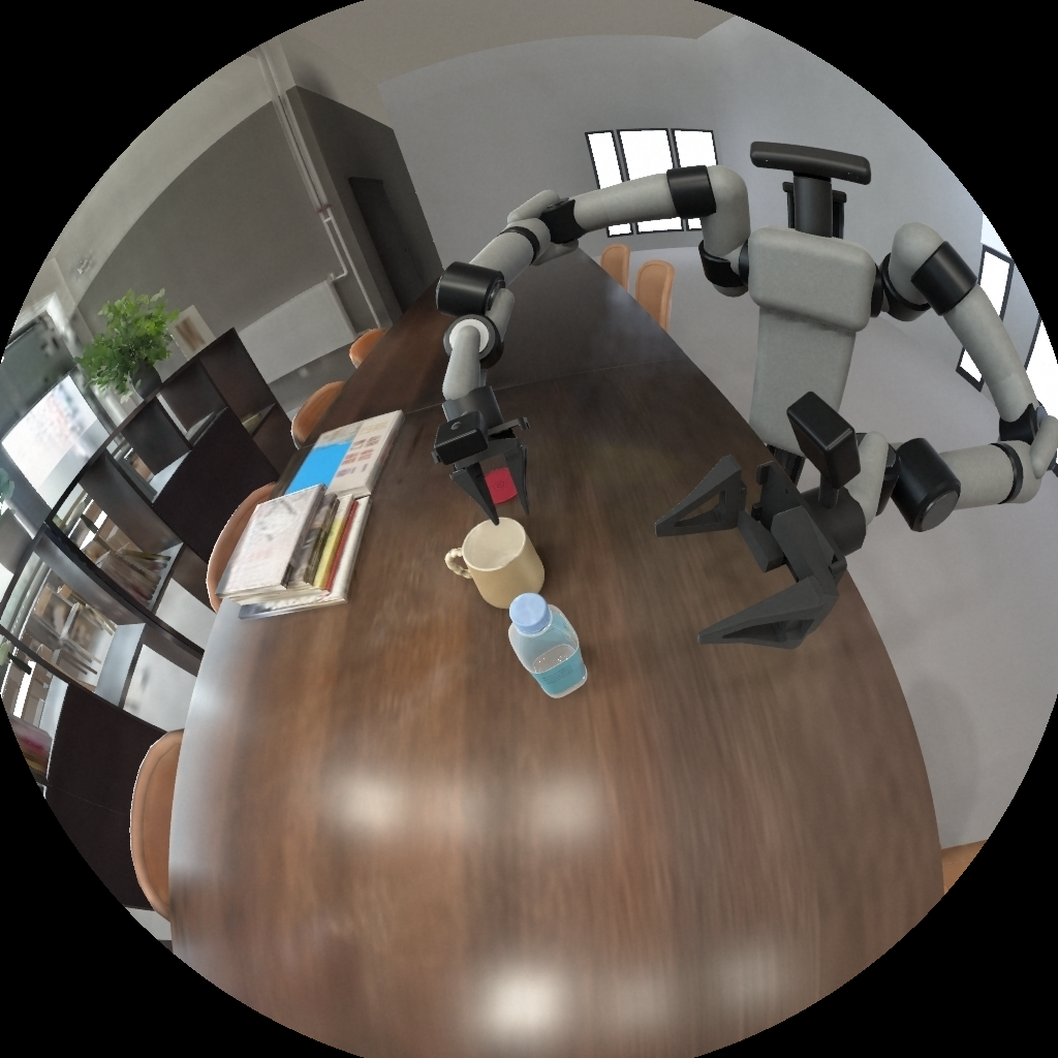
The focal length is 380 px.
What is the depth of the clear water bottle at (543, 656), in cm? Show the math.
Physical size ~ 5.3 cm
Endpoints: (524, 666), (578, 639)
Size in the image = sqrt((578 - 524)**2 + (666 - 639)**2) = 60 px
Depth = focal length * physical size / size in the image = 380 * 5.3 / 60 = 33.6 cm
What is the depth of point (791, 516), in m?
0.205
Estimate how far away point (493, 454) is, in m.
0.376
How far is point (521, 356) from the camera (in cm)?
100.2
